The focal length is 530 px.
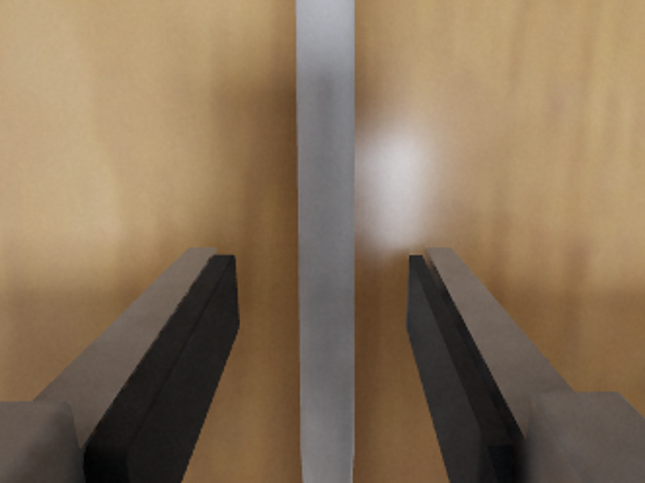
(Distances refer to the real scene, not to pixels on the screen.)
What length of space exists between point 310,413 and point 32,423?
5.7 centimetres

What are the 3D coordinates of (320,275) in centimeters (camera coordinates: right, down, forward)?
(0.0, 0.5, 8.4)

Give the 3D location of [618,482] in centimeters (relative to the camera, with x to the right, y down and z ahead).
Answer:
(1.7, 1.3, 2.8)

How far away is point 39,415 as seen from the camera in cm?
3.6

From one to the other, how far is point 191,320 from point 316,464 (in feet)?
0.136

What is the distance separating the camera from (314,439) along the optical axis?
0.284 feet

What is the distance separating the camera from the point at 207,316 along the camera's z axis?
6.4cm

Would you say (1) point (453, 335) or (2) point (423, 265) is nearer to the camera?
(1) point (453, 335)

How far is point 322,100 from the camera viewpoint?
3.20 inches

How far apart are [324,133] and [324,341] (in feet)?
0.106

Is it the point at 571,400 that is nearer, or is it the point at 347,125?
the point at 571,400

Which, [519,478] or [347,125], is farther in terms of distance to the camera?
[347,125]

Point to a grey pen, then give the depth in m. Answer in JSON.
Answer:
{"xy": [320, 189], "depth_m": 0.083}

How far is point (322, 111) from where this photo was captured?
0.081m

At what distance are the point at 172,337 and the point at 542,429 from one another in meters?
0.037

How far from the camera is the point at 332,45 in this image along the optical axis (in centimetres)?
8.1

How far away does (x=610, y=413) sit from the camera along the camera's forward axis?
0.112ft

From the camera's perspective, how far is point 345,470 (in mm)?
88
